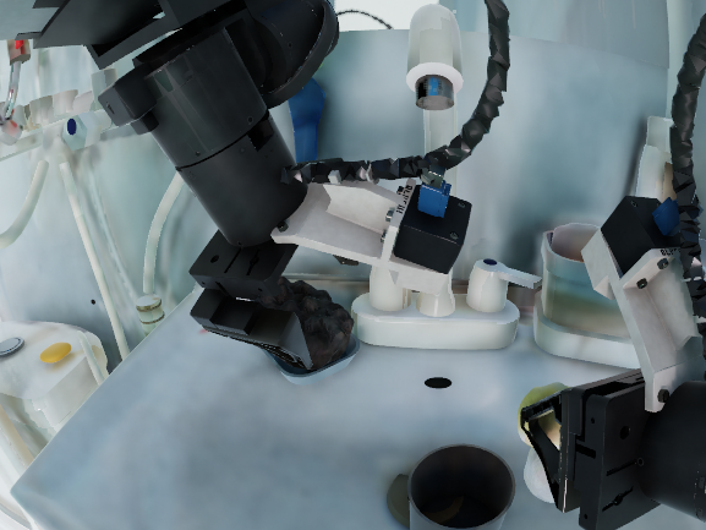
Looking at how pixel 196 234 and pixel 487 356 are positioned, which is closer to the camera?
pixel 487 356

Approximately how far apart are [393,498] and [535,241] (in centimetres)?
30.9

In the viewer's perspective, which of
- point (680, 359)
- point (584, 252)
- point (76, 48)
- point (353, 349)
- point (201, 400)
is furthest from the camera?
point (76, 48)

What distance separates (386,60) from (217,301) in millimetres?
288

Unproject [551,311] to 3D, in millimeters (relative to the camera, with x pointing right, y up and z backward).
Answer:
(191, -42, -335)

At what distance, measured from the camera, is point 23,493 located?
0.16 metres

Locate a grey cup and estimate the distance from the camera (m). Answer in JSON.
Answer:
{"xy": [475, 469], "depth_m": 0.294}

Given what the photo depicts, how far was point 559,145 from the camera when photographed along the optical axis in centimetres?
35.6

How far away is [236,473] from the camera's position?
0.28 metres

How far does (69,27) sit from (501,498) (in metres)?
0.41

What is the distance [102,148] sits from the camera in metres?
0.42

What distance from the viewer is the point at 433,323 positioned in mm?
350

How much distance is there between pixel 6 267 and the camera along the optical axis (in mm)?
529

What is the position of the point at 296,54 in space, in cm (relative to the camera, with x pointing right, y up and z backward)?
(-2.9, 11.2, -18.3)

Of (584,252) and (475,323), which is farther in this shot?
(475,323)

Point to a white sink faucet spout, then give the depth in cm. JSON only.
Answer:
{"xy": [439, 78], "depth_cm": 16.4}

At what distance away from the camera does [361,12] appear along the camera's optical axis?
1.079ft

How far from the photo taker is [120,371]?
0.957ft

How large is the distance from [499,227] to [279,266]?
0.29m

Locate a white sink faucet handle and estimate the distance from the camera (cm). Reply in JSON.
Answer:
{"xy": [493, 288], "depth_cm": 34.6}
